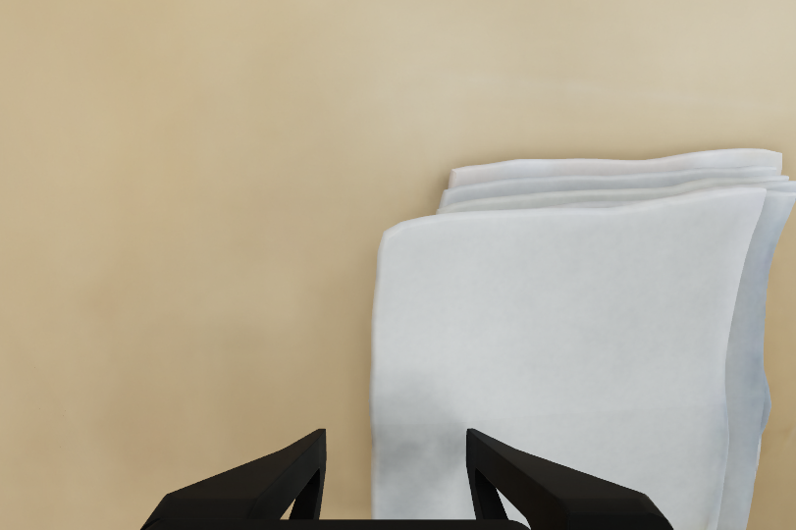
Question: Estimate the vertical offset, in the gripper's own frame, from the end-effector axis to the spot at [16, 477].
Answer: down: 7 centimetres

Question: which way in the cam pic up or down so the jaws face the spot at [614, 303]
Answer: up

Question: Find the distance between the spot at [614, 303] and the camera.
Answer: 16 centimetres

Question: Along the approach vector, what's the offset from the TCP to the spot at [16, 477]?
Answer: 8 centimetres

Question: left or right for the spot at [16, 477]
Answer: left

